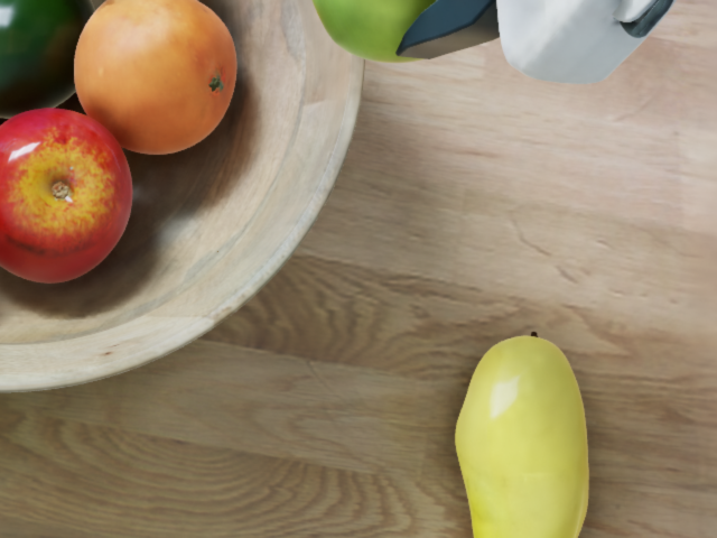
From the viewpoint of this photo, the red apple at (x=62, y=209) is 74.0 centimeters away.
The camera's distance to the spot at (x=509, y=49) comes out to 56.3 centimeters.
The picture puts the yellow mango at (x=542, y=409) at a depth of 78.8 centimeters.
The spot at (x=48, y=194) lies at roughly 74.0 centimeters from the camera.
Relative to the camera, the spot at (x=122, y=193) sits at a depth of 75.6 centimeters.
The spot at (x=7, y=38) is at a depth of 76.8 centimeters.
